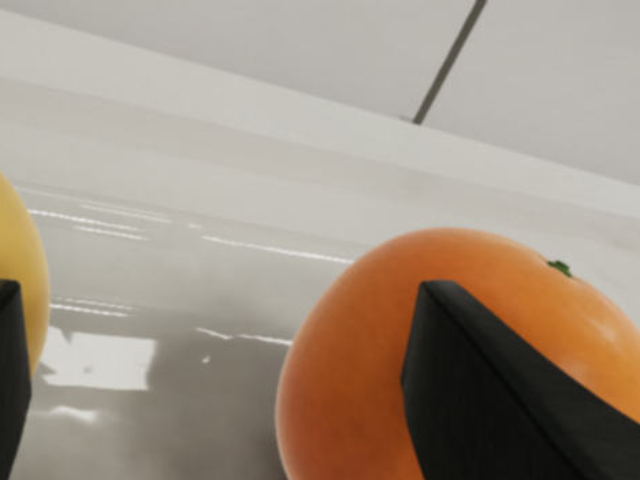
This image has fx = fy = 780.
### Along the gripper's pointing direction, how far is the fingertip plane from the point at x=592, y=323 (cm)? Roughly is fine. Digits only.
1

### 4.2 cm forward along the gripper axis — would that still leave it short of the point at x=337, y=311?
No.

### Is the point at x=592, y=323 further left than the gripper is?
No.

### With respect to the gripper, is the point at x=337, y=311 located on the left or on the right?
right

